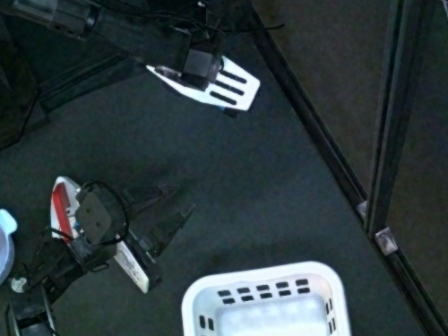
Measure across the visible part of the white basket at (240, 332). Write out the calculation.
True size ≈ 20.1 cm
Opposite edges: (182, 314), (348, 314)
Size in the image = 348 − 182 = 166 px
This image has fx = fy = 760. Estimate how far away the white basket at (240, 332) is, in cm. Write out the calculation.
Depth = focal length × true size ÷ size in the image = 760 × 20.1 ÷ 166 = 92.0 cm
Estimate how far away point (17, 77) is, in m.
1.15
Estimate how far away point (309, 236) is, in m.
1.06
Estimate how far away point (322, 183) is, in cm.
108.3
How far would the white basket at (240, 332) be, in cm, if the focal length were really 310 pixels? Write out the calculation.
Depth = focal length × true size ÷ size in the image = 310 × 20.1 ÷ 166 = 37.5 cm
